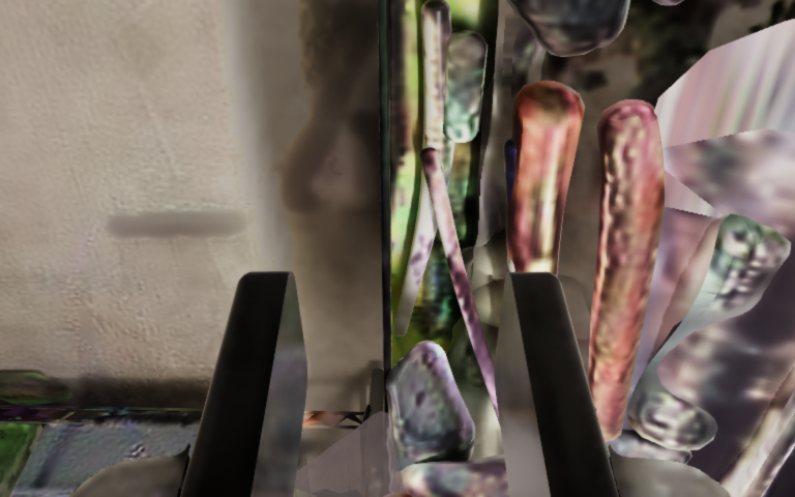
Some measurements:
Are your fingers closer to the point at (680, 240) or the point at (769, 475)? the point at (680, 240)
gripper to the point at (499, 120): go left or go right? right
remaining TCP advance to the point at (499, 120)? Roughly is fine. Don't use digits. eleven centimetres
